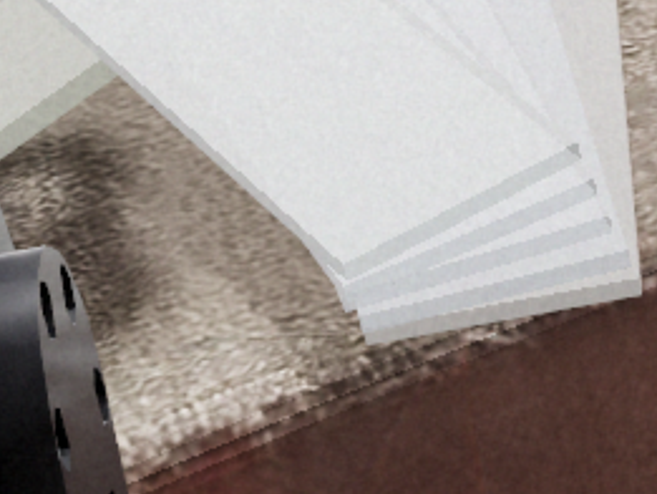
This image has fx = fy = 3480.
Input: The spot at (79, 180) is less than 40 centimetres from camera, true? (yes/no)
Output: No
Input: Camera distance of the spot at (333, 293)? Round it. Spell it out.
Output: Fifty-five centimetres
Input: Based on this photo, what's the distance between the spot at (265, 490) and the spot at (368, 432)? Round it. Spell it out.
Output: Two centimetres
Input: What distance is there between the spot at (502, 480) and the spot at (79, 180)? Round it. Spell it out.
Output: Nine centimetres
Input: Where along the depth axis is the spot at (142, 215), counting from the camera? Round it. Spell it out.
Output: Fifty-eight centimetres
